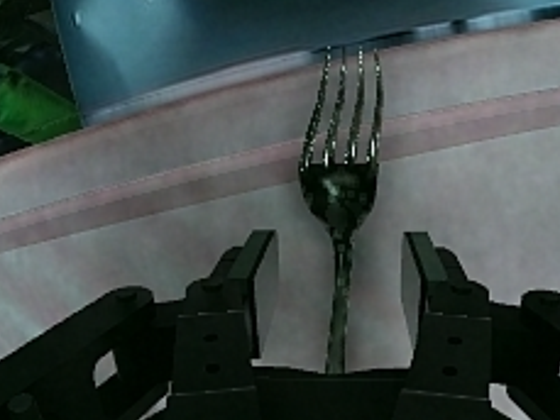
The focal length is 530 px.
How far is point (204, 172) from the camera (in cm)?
18.0
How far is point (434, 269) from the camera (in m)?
0.126
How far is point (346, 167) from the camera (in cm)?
15.9
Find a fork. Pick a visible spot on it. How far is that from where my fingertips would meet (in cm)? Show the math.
Where the fingertips would meet: pixel (339, 269), depth: about 15.3 cm
Fork: pixel (343, 199), depth: about 16.4 cm
Forward = object depth - fingertip depth = 16.4 - 15.3 = 1.1 cm
Right of the fingertips: about 0.1 cm
Down from the fingertips: about -2.1 cm
Total distance = sqrt(forward^2 + right^2 + down^2) = sqrt(1.1^2 + 0.1^2 + (-2.1)^2) = 2.4 cm
